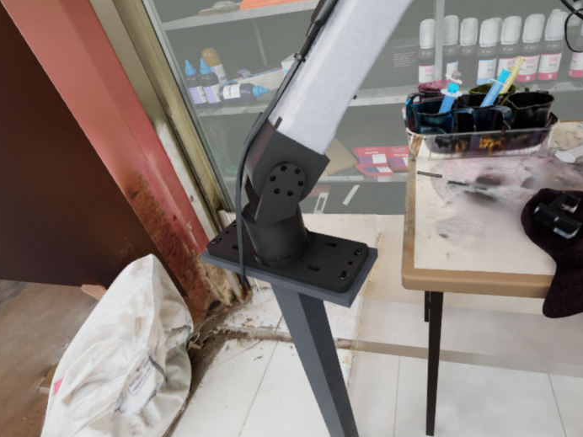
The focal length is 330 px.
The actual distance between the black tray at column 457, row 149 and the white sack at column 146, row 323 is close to 83.5 centimetres.
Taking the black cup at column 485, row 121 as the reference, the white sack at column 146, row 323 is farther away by 44.2 centimetres.
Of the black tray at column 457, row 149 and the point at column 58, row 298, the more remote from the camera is the point at column 58, row 298.
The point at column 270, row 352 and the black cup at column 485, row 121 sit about 93.0 centimetres from each other.
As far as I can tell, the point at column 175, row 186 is 91.9 centimetres from the camera.
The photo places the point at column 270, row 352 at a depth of 108.5 centimetres.
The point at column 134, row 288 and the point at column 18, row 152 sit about 61.0 centimetres from each other.
